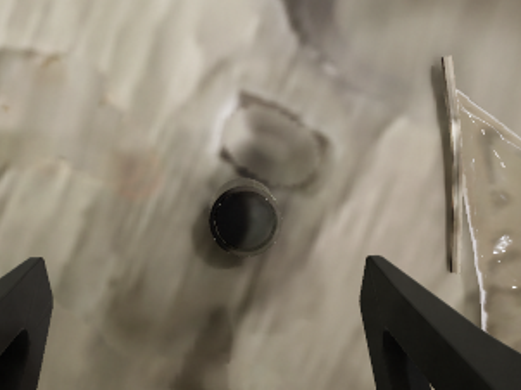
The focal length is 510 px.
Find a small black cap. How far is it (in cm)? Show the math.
Pixel: (233, 225)
Edge pixels: (226, 183), (261, 253)
Span in the image = √((261 − 226)² + (253 − 183)²) = 78 px
Physical span ≈ 2.6 cm
Depth = focal length × physical span ÷ span in the image = 510 × 2.6 ÷ 78 = 17.0 cm
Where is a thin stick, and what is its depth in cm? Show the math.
Pixel: (454, 109)
Edge pixels: (449, 55), (459, 272)
Span in the image = √((459 − 449)² + (272 − 55)²) = 217 px
Physical span ≈ 7.6 cm
Depth = focal length × physical span ÷ span in the image = 510 × 7.6 ÷ 217 = 17.9 cm
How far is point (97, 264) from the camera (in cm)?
19.2
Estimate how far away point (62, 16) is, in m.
0.19
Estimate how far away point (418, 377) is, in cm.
9.3
